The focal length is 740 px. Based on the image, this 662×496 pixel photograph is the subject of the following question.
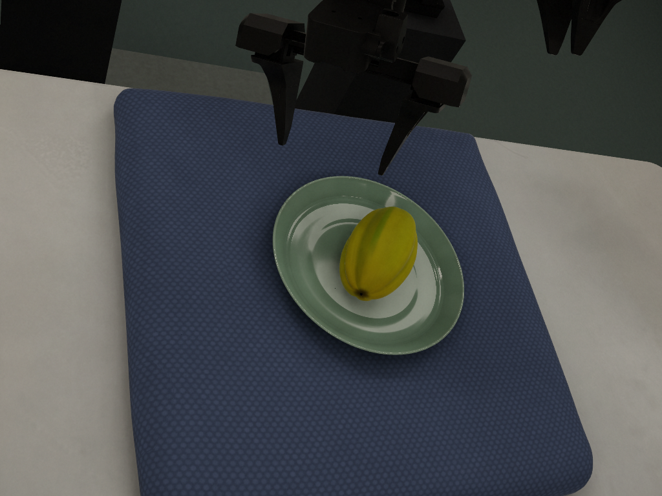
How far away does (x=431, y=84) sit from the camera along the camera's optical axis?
0.56m

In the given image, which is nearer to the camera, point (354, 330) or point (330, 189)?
point (354, 330)

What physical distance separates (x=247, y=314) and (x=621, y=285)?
53.1cm

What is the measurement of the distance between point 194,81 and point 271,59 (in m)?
1.36

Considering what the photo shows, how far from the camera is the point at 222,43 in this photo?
201.6cm

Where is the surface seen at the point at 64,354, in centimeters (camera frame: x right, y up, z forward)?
(-22.2, -8.9, 61.6)

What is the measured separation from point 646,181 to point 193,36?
4.305ft

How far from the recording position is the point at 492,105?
2342 mm

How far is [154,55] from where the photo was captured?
6.187 ft

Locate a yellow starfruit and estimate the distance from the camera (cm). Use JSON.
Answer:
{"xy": [393, 251], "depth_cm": 65.6}

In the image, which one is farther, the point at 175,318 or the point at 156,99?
the point at 156,99

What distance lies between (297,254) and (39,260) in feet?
0.75

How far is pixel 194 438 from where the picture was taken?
56.6cm

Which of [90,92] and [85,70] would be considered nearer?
[90,92]

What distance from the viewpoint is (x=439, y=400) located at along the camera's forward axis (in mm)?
673

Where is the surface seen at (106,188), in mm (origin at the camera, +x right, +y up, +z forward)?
(-219, 58, 722)

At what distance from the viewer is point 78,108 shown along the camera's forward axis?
0.76m

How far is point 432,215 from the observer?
80.3 centimetres
